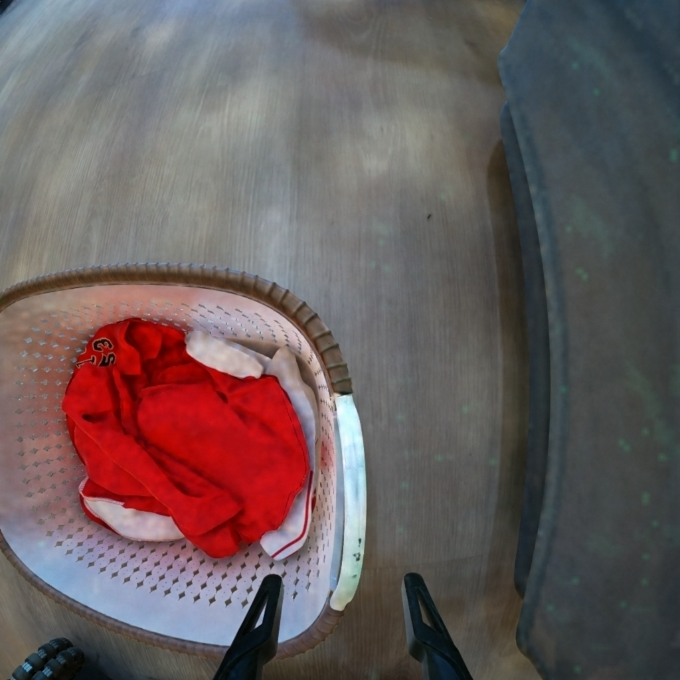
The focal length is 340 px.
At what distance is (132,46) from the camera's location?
0.344m

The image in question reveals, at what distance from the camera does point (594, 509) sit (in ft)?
0.442

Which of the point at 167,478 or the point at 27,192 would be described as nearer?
the point at 167,478

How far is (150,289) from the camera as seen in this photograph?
17.0 cm

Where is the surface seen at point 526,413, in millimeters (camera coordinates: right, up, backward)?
(184, -72, -299)

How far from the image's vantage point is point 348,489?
130 millimetres

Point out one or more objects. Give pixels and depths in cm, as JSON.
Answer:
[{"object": "white clothing", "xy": [204, 344], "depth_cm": 24.4}, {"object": "red clothing", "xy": [223, 431], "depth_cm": 24.0}, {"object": "laundry basket", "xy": [149, 296], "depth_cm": 18.6}]

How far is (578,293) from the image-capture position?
6.43 inches

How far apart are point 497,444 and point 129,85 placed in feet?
2.139

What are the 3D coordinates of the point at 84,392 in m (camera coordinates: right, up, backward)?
(-0.199, -0.041, -0.215)

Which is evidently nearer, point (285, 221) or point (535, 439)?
point (535, 439)

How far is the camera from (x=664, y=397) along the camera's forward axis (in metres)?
0.098

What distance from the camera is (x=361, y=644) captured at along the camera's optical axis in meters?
0.277

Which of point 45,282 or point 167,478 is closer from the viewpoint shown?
point 45,282

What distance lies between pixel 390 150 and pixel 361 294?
162 mm

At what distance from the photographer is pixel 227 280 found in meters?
0.153

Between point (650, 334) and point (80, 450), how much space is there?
425 millimetres

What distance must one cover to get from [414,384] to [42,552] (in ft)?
1.192
